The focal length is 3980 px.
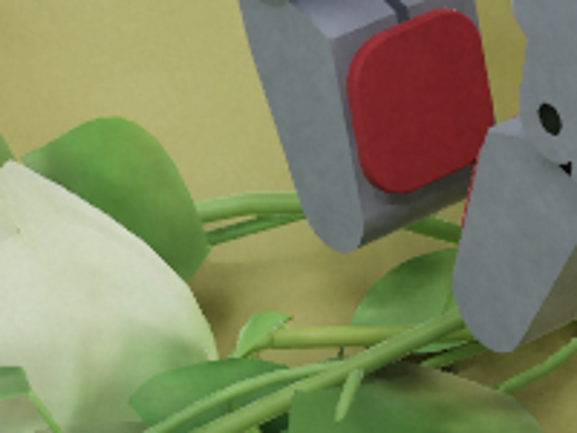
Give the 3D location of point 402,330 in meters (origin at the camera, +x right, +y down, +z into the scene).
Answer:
(0.021, 0.021, 0.749)

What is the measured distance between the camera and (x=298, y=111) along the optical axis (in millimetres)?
732

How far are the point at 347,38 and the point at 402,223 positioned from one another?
0.130ft

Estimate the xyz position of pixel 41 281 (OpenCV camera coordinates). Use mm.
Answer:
(-44, 12, 711)

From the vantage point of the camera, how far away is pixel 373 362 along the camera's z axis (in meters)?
0.724

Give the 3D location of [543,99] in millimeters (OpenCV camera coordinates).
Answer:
(43, -20, 669)

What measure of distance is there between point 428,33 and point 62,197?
0.074 m

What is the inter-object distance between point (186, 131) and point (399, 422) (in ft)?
0.451

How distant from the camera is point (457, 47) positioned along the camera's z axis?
73.1cm

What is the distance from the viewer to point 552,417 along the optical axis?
29.35 inches

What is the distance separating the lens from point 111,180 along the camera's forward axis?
29.78 inches

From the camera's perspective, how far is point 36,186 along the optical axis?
0.730 m

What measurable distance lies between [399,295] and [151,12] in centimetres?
13.7

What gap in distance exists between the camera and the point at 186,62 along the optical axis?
0.853m

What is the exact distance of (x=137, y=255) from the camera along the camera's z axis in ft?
2.387

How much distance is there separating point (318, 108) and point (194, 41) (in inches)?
5.34

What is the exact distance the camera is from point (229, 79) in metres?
0.846
